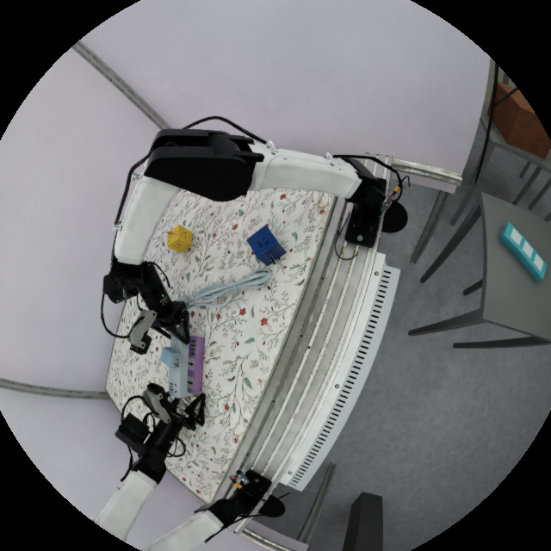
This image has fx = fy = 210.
Prompt: Report the point-to-point distance between the yellow cube plug adapter seen at column 177, row 240 and the blue-grey power strip seen at column 182, row 384.
Response: roughly 413 millimetres

Prompt: Report the point-to-point distance between the teal rectangular bar seen at column 510, row 241 and the dark blue cube seen at column 263, row 251.
Response: roughly 587 millimetres

Prompt: Report the point-to-point distance between the point at column 130, row 221 and the point at column 327, row 341.
Response: roughly 415 millimetres

Prompt: Report the point-to-point distance between the light blue plug seen at column 167, row 352 and the point at column 202, row 402.
Response: roughly 156 millimetres

Prompt: Report the point-to-point distance between the point at column 374, row 347 and the point at column 373, row 397.
Response: roughly 812 millimetres

Prompt: Report the point-to-point distance between the point at column 337, row 156 and the point at column 275, row 454.
Response: roughly 619 millimetres

